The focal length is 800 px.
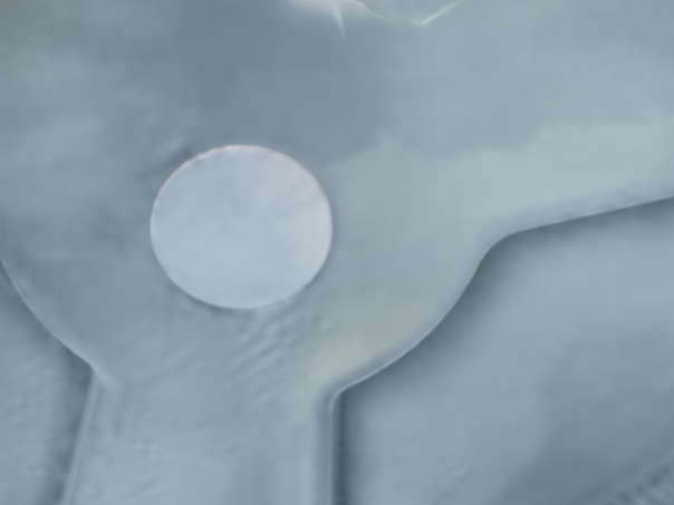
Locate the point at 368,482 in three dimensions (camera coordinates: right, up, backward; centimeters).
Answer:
(0.7, -4.8, -16.6)

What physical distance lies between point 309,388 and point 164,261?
0.034 m

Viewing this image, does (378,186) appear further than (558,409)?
No

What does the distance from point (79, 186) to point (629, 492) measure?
0.131 metres

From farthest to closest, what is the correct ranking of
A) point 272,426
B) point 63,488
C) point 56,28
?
point 63,488 → point 272,426 → point 56,28

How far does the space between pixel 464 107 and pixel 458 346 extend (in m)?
0.054

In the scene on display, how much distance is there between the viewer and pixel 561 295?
14.9 cm

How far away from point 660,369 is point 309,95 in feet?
0.308

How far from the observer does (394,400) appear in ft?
0.513

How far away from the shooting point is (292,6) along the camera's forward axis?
0.103 m

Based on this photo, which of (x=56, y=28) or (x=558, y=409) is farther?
(x=558, y=409)

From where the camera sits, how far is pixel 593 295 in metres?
0.149

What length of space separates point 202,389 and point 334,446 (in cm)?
3.6

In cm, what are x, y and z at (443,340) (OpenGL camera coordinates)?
(1.9, -1.6, -15.0)

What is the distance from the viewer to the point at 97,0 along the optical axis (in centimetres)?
9.9

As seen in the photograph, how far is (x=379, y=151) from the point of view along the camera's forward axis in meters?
0.113

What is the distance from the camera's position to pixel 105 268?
117 millimetres

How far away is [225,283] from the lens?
0.391 feet

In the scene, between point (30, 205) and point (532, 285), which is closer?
point (30, 205)

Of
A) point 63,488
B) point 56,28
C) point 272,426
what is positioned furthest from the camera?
point 63,488

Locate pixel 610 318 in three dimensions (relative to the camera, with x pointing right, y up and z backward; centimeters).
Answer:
(5.0, -1.2, -15.2)

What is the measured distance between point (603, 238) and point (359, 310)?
0.154 feet

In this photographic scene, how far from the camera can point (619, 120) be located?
116 mm
